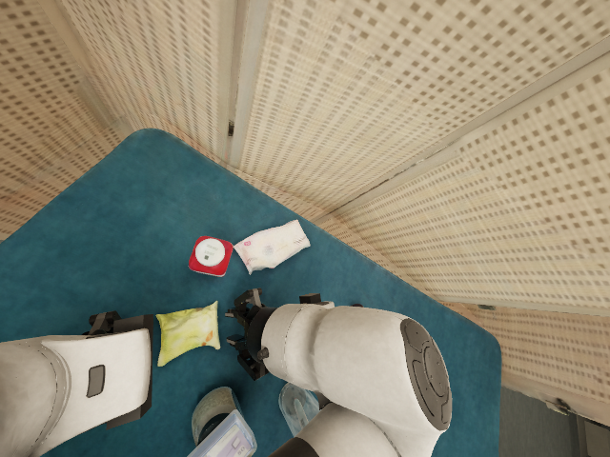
- the spot at (407, 130) depth value: 445 millimetres.
- the yellow green snack bag at (185, 329) distance to camera: 384 millimetres.
- depth at the spot at (31, 390): 134 millimetres.
- nearer of the spot at (316, 246) and the spice jar at (208, 407): The spice jar at (208, 407).
- distance between the spot at (407, 130) and the spot at (130, 253): 637 millimetres.
